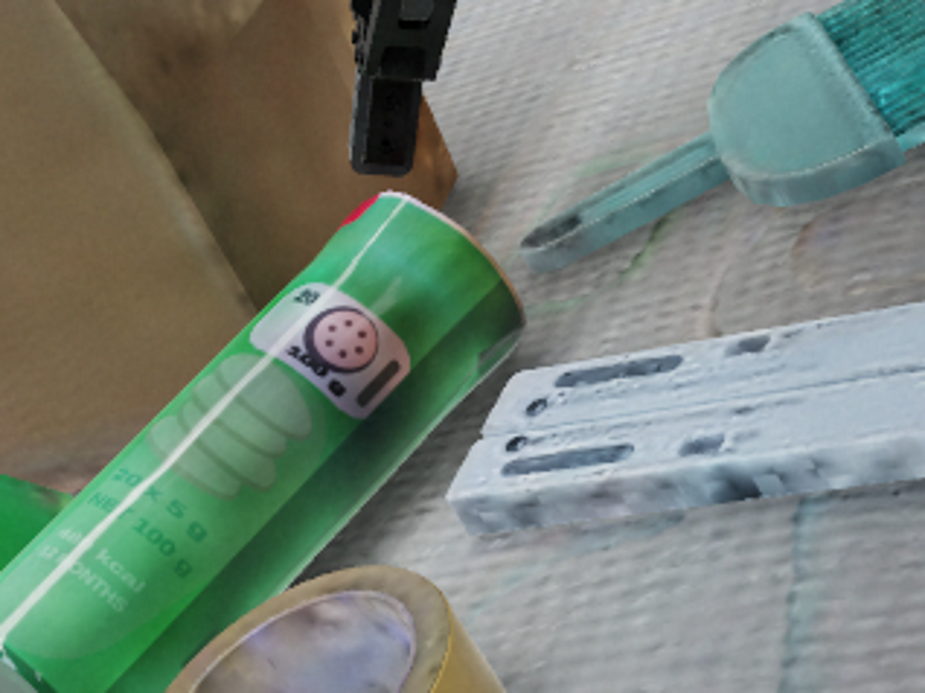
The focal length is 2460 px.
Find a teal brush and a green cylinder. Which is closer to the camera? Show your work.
Teal brush: at (839, 103), depth ~ 85.1 cm
Green cylinder: at (254, 423), depth ~ 76.7 cm
Depths: 76.7 < 85.1
Answer: green cylinder
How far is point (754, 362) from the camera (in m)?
0.734
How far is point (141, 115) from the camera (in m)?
0.814
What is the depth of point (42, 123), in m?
0.829
